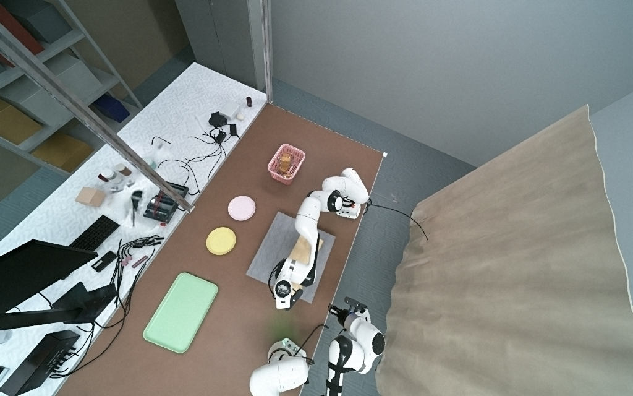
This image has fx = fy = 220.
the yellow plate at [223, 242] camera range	1.48 m
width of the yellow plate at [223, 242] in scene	0.19 m
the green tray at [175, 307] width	0.26 m
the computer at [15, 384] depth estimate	0.98 m
